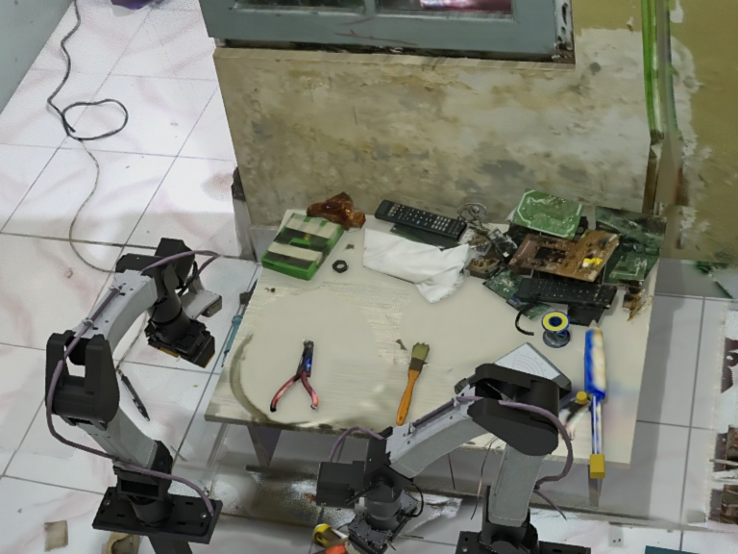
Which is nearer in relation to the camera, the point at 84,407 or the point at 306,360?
the point at 84,407

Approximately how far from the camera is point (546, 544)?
218.4cm

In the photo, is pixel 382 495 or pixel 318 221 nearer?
pixel 382 495

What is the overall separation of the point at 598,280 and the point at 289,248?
606 millimetres

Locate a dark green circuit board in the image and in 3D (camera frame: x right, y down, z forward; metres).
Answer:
(651, 223), at (0.525, -0.099, 2.587)

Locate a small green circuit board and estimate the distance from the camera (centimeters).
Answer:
(627, 266), 254.3 centimeters

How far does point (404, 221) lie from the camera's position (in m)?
2.74

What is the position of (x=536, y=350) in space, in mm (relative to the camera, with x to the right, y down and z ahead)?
(296, 130, 2447)

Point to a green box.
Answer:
[313,235]

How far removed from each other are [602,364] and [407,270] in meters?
0.45

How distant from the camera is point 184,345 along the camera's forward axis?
2.30 meters

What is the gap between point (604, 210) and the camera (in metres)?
2.60

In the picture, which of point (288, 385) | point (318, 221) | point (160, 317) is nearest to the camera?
point (160, 317)

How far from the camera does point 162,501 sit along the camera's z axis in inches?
90.25

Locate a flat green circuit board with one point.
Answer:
(510,283)

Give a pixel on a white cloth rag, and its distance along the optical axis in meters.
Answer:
(434, 269), 2.630 meters

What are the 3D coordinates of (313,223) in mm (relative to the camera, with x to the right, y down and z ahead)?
(-110, -106, 2766)

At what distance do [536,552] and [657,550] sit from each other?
34.4 cm

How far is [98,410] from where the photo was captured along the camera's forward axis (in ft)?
6.60

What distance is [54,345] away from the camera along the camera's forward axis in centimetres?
201.8

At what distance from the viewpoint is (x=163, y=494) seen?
7.435 ft

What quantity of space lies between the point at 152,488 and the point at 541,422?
73.1 cm

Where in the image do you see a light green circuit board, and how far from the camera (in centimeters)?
[529,207], 262.1 centimeters
